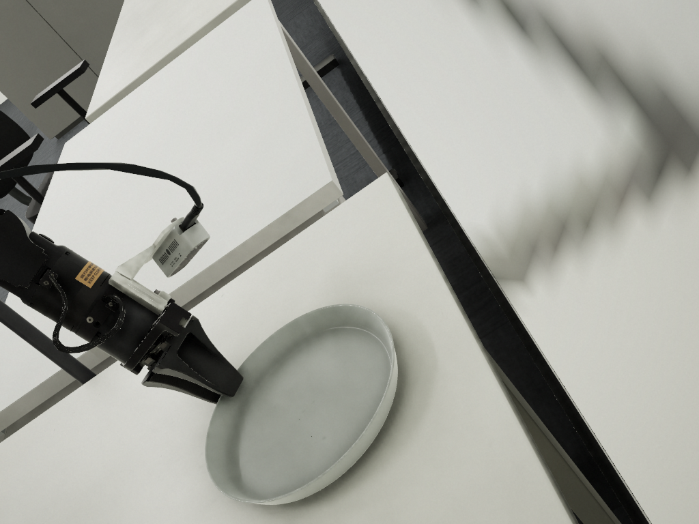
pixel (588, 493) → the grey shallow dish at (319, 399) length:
15 inches
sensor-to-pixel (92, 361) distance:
36 inches
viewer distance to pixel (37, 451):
33 inches
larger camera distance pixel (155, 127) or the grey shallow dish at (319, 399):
Pixel (155, 127)
